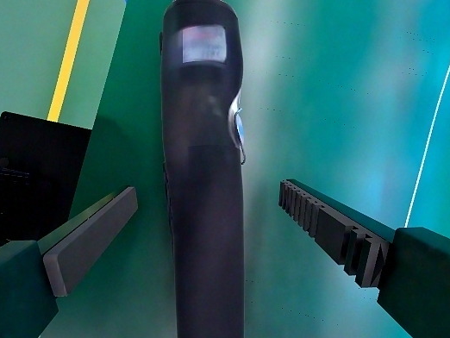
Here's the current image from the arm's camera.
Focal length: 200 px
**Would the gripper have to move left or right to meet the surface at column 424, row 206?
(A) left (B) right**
(B)

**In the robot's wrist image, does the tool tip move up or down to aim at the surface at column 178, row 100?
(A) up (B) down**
(A)

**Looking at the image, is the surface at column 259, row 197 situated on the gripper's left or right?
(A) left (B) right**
(B)

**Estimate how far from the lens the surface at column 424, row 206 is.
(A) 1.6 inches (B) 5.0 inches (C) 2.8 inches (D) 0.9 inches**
(B)

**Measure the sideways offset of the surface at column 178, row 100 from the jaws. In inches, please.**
Left: 0.5 inches.

